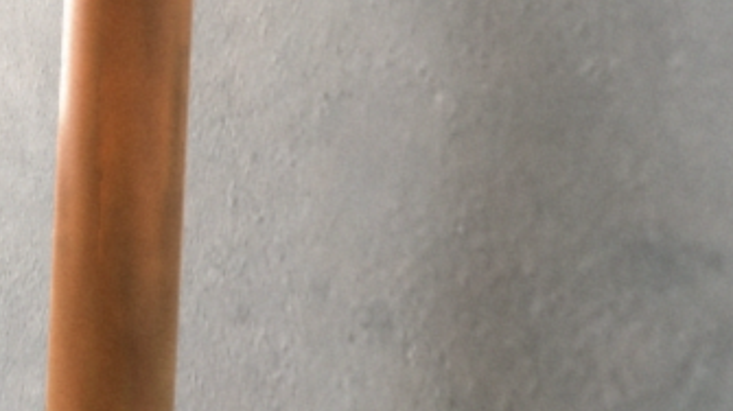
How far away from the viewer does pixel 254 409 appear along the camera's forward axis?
0.949 ft

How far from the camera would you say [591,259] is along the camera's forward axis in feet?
0.73

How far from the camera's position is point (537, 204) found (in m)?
0.23

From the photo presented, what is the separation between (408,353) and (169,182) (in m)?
0.10

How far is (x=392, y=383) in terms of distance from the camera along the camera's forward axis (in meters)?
0.26

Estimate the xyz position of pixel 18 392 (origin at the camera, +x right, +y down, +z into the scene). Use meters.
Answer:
(-0.186, 0.100, 0.382)

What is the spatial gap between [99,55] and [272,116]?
0.10m

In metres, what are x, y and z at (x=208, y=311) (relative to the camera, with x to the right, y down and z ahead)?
(-0.065, 0.043, 0.306)

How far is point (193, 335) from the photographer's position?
310mm

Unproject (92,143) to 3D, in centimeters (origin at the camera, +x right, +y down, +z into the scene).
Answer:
(-7.6, -1.7, 20.5)

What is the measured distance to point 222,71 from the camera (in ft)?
1.01

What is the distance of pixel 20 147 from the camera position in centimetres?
39.0

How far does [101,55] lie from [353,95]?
0.10 metres

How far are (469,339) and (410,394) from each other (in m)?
0.03

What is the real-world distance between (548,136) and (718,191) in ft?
0.15

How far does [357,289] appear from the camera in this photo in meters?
0.27

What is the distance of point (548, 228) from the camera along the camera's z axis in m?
0.23
